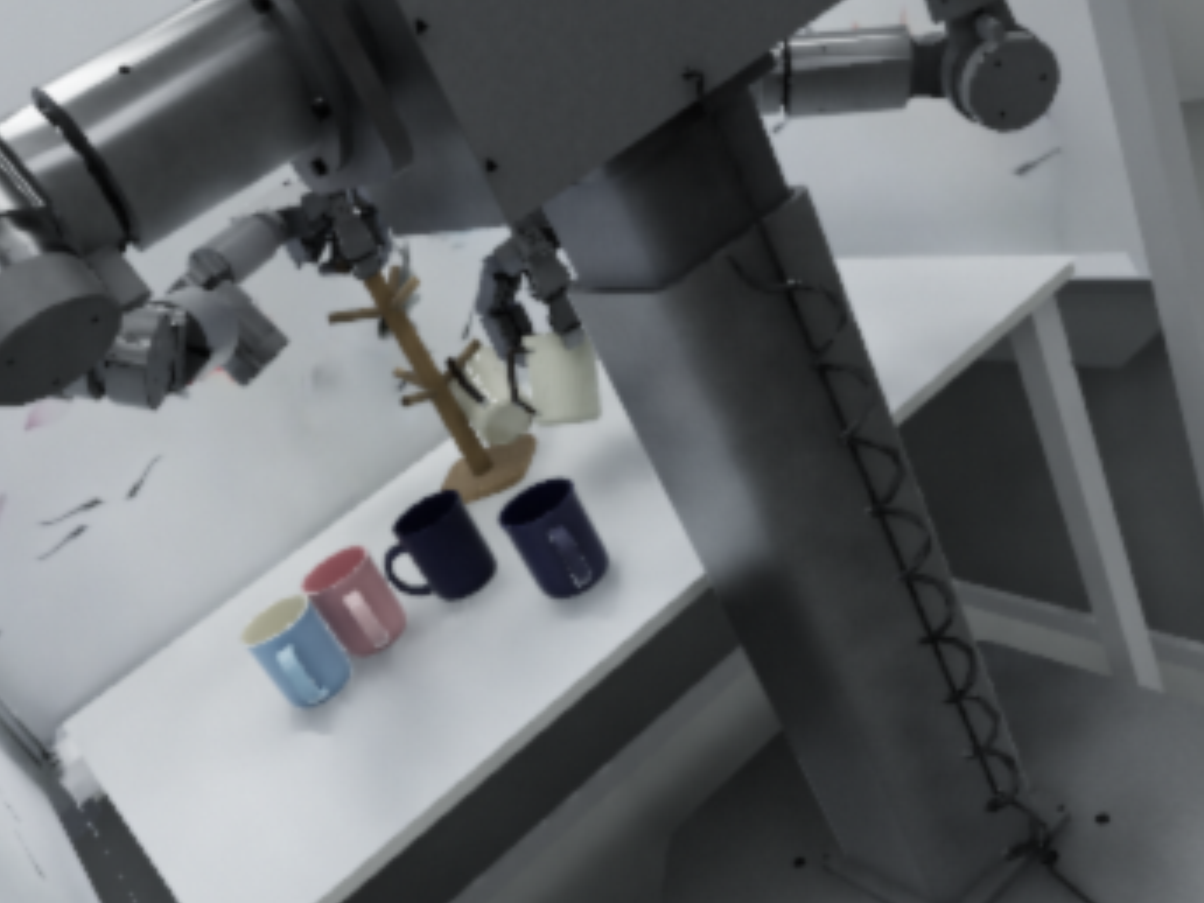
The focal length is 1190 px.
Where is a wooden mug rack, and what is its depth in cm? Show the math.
Pixel: (495, 460)
Endpoints: (372, 308), (508, 489)
Size in pixels = √((508 - 372)² + (489 - 308)²) = 226 px
Actual size ≈ 26.2 cm
Depth = focal length × actual size / size in pixels = 1190 × 26.2 / 226 = 138.0 cm
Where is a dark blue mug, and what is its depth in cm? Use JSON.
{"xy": [537, 512], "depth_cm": 118.1}
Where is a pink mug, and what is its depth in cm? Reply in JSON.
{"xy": [348, 589], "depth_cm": 120.8}
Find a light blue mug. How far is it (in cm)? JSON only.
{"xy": [299, 659], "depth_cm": 118.5}
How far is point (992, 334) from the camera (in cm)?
121.2
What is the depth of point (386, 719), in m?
1.136
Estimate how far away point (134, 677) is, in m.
1.514
